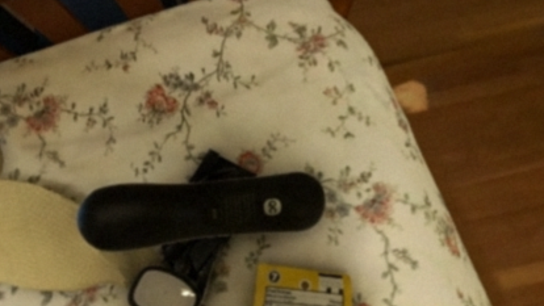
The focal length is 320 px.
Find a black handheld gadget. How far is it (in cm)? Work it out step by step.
Pixel: (296, 201)
Opposite edges: (76, 222), (325, 195)
Size in pixels = √((325 - 76)² + (222 - 195)²) = 250 px
Physical size ≈ 18.8 cm
Depth = focal length × physical size / size in pixels = 320 × 18.8 / 250 = 24.1 cm
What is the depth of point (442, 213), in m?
0.321
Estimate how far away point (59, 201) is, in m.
0.259
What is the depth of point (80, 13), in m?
0.955
